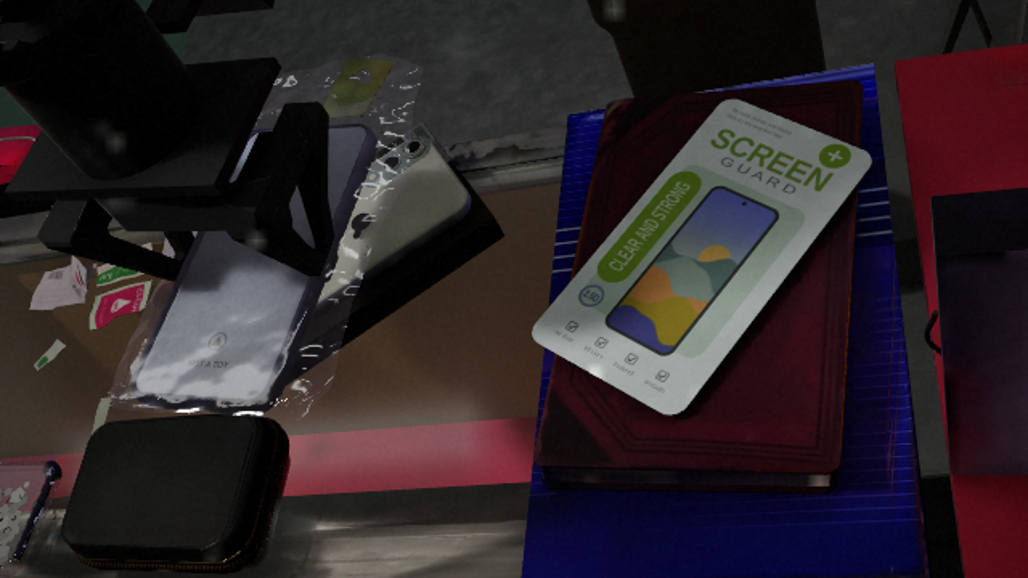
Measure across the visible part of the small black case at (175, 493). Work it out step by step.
Actual size ≈ 7.9 cm
Edges: (173, 571), (178, 415)
Size in pixels = sqrt((178 - 173)^2 + (571 - 415)^2) = 156 px
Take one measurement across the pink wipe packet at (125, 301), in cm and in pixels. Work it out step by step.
Actual size ≈ 4.0 cm
Edges: (90, 315), (149, 293)
Size in pixels = sqrt((149 - 90)^2 + (315 - 293)^2) = 63 px
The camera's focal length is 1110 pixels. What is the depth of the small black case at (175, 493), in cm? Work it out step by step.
Distance = focal length * actual size / size in pixels = 1110 * 7.9 / 156 = 56.2 cm
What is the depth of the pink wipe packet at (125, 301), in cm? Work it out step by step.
Distance = focal length * actual size / size in pixels = 1110 * 4.0 / 63 = 70.5 cm
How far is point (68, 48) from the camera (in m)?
0.374
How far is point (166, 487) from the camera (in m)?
0.547
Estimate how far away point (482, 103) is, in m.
2.314
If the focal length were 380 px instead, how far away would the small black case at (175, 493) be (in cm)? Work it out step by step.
Distance = focal length * actual size / size in pixels = 380 * 7.9 / 156 = 19.2 cm
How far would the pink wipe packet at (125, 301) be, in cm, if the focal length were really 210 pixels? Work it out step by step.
Distance = focal length * actual size / size in pixels = 210 * 4.0 / 63 = 13.3 cm
